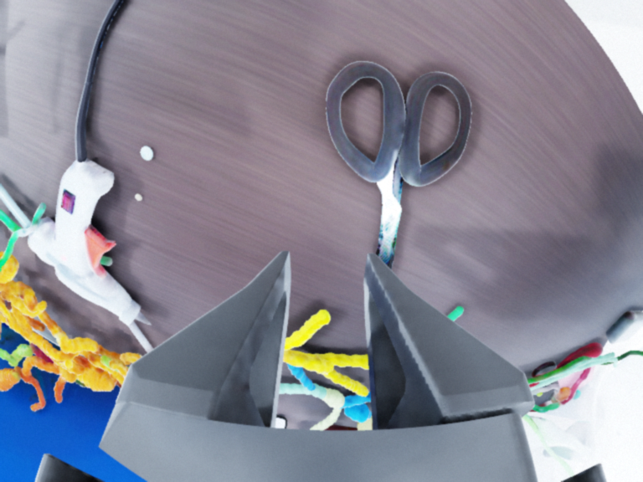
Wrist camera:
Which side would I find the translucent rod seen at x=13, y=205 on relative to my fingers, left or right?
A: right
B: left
B: left
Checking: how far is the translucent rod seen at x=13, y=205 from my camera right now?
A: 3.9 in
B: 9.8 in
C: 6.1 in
C: 6.1 in
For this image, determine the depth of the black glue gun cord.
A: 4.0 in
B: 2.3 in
A: 4.0 in
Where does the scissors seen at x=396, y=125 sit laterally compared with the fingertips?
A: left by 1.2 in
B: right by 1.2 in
B: right by 1.2 in
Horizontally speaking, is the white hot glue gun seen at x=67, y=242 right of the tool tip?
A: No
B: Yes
A: No
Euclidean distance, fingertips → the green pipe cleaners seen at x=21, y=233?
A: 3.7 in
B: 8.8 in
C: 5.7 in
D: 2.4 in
B: 8.8 in
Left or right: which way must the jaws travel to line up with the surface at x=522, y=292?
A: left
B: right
B: right
